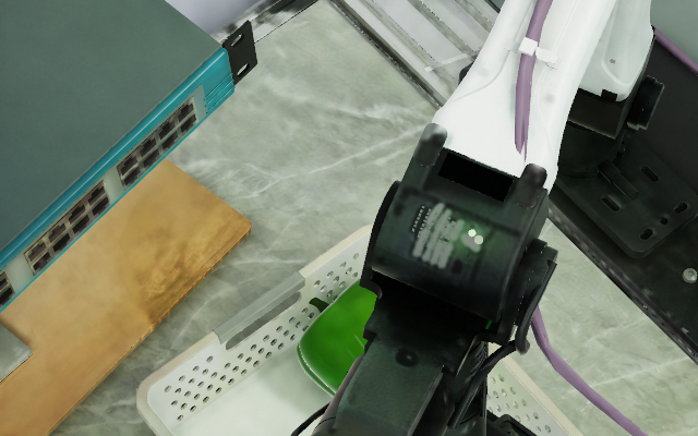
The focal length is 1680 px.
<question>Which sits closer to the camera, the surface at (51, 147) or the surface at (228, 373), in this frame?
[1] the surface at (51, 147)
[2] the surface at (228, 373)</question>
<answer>1</answer>
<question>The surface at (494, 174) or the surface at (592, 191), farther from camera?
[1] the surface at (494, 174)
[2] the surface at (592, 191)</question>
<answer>2</answer>
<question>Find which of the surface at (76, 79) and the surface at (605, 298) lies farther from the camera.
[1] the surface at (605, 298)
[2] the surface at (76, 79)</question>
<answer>1</answer>
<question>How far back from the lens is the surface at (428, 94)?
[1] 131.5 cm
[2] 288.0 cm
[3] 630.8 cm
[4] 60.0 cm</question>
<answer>1</answer>
